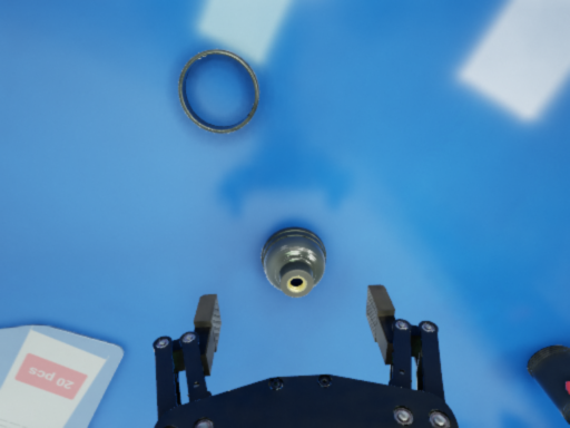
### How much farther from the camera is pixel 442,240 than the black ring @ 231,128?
About 1.8 in

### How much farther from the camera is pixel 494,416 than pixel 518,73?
About 4.9 in

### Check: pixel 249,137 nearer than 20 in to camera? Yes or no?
Yes

